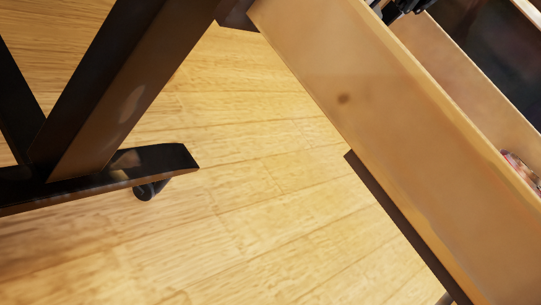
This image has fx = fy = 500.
Looking at this photo, what's the depth of the measuring cup at (540, 183), in centimeters?
59.2
In this photo, does the point at (324, 270) lie less than 80 centimeters from the point the shot was taken from?
no
How do the point at (219, 218) and the point at (341, 124) compare, which is closer to the camera?
point at (341, 124)
Between the measuring cup at (540, 183) and the point at (219, 218), how far is it, in centimeters?
78.4
